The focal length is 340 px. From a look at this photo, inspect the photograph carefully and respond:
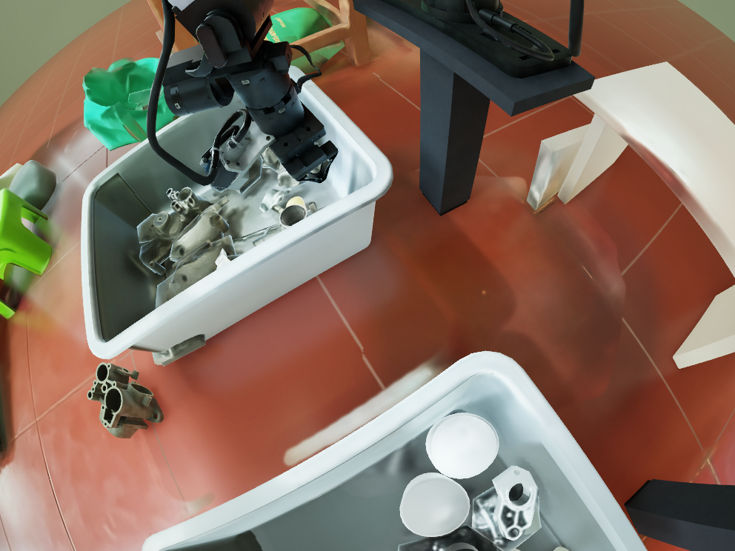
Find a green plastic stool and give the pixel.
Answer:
(14,241)

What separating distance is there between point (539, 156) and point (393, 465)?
39.3 cm

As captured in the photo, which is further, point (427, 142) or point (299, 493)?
point (427, 142)

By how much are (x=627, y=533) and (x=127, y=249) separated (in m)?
0.670

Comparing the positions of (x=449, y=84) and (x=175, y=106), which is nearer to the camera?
(x=449, y=84)

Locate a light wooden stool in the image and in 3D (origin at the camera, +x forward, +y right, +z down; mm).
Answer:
(667, 113), at (233, 315, -170)

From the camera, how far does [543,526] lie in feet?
0.894

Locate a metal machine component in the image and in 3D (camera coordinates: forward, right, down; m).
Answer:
(510, 521), at (0.230, 0.128, 0.217)

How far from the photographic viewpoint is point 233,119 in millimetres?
359

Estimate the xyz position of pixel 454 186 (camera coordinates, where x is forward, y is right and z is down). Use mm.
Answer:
(403, 107, -109)

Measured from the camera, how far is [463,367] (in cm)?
23.7

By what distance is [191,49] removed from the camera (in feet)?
0.863

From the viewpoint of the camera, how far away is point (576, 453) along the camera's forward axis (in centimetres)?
19.8

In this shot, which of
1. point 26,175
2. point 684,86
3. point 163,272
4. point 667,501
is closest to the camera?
point 667,501

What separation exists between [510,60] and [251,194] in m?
0.420

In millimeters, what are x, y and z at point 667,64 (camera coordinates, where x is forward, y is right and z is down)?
(273, 406, -285)

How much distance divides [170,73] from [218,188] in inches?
8.96

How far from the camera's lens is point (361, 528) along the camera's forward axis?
0.300m

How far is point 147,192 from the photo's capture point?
454 millimetres

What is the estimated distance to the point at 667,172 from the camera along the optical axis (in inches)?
8.33
